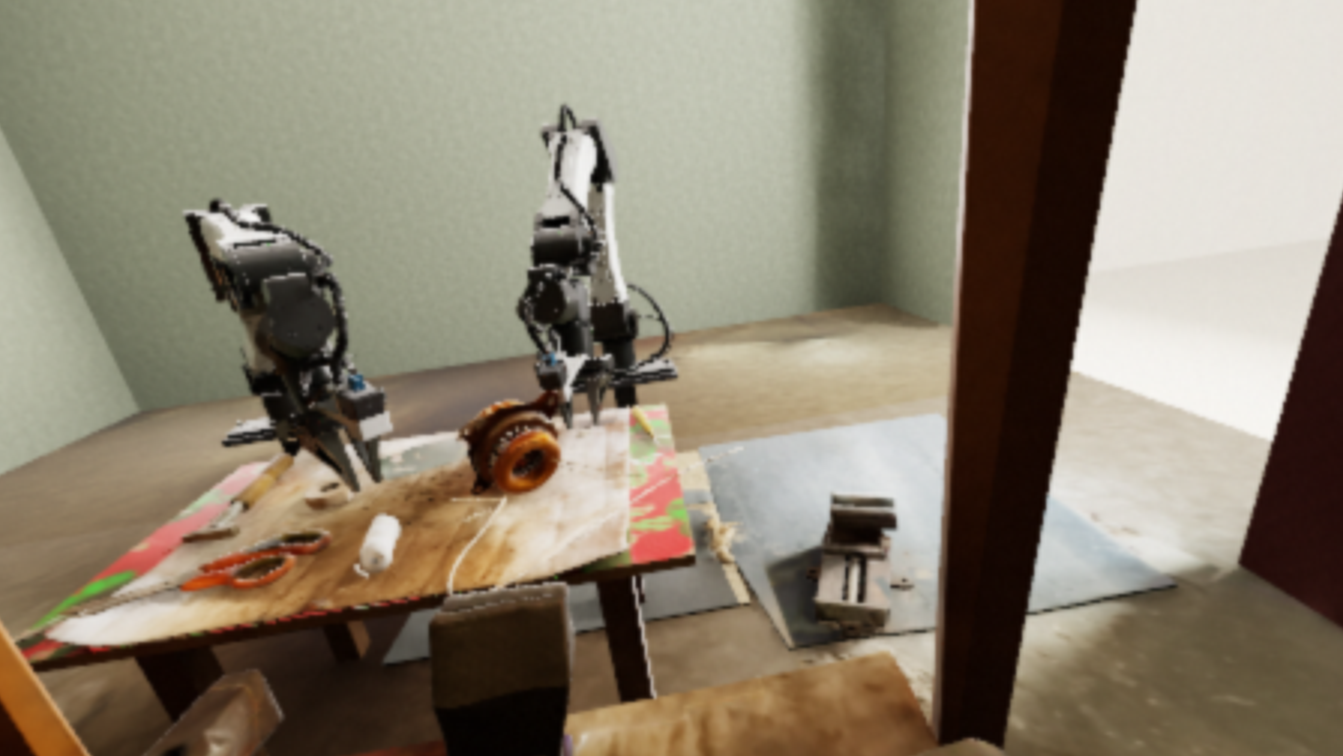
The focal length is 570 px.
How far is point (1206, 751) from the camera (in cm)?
63.1
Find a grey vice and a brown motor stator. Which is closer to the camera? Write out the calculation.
Grey vice: pixel (855, 577), depth ≈ 91.2 cm
Brown motor stator: pixel (508, 445), depth ≈ 63.3 cm
Depths: 63.3 < 91.2
Closer: brown motor stator
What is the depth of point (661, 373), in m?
1.081
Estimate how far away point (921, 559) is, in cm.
98.1
